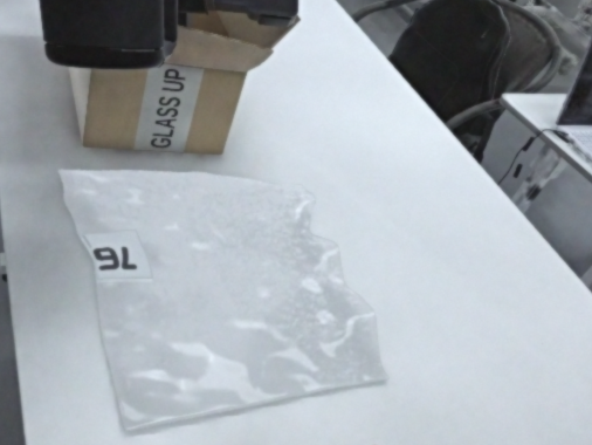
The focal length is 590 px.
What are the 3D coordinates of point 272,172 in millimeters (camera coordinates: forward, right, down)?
(644, -26, -54)

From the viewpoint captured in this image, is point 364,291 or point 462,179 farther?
point 462,179

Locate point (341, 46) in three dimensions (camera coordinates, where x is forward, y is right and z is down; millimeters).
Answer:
(968, 74, -289)

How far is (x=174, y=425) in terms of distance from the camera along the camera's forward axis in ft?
1.295

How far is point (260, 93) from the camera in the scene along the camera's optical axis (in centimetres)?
76.5

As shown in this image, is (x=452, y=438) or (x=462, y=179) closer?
(x=452, y=438)

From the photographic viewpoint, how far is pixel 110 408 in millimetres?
390

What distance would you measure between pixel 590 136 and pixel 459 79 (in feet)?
1.359

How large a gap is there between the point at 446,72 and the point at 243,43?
121.8cm

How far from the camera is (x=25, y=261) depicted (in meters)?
0.454

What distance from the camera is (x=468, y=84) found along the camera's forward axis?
5.214 feet

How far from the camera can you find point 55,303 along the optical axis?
0.435 metres

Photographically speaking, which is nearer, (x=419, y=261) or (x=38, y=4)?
(x=419, y=261)

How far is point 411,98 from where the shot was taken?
0.908 m

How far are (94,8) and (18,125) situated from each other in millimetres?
261

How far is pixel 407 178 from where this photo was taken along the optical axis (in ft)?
2.392

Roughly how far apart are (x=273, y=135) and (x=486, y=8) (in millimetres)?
1126
